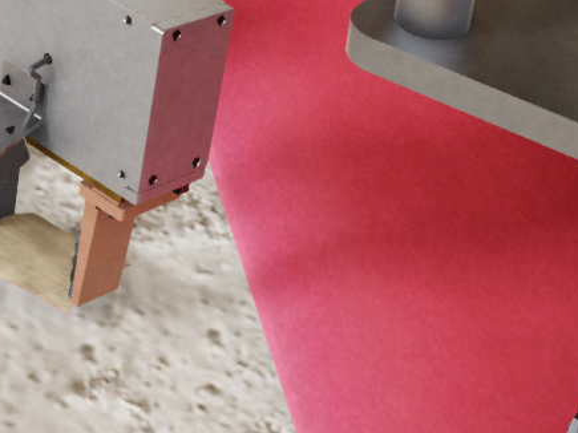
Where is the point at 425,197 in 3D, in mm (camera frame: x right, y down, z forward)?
(72, -10, 935)

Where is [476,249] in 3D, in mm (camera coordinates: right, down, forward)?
(95, 16, 902)

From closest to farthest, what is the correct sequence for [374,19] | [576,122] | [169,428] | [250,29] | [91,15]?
1. [576,122]
2. [374,19]
3. [91,15]
4. [169,428]
5. [250,29]

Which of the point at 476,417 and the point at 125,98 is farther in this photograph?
the point at 476,417

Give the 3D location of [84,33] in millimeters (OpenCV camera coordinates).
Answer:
(-85, -76, 738)

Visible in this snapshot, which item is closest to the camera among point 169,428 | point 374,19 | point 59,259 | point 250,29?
point 374,19

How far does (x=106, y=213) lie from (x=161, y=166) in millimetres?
48

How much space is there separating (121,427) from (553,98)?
0.38m

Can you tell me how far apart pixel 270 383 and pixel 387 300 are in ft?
0.27

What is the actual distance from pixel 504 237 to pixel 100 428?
0.824 ft

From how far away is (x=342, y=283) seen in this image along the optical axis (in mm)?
867

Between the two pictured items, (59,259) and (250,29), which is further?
(250,29)

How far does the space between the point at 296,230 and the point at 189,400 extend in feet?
0.45

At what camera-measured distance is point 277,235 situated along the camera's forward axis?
895 mm

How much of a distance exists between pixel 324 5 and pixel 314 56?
0.06m

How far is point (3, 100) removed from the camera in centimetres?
77.9

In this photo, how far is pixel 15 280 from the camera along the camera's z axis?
0.83 metres

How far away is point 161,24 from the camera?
0.71m

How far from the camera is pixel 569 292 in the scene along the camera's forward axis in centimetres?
88.1

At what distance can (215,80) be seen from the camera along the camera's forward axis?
0.75 m

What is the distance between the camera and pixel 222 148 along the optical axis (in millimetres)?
955

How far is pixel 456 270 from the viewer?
0.89 m

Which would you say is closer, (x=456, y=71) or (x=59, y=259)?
(x=456, y=71)
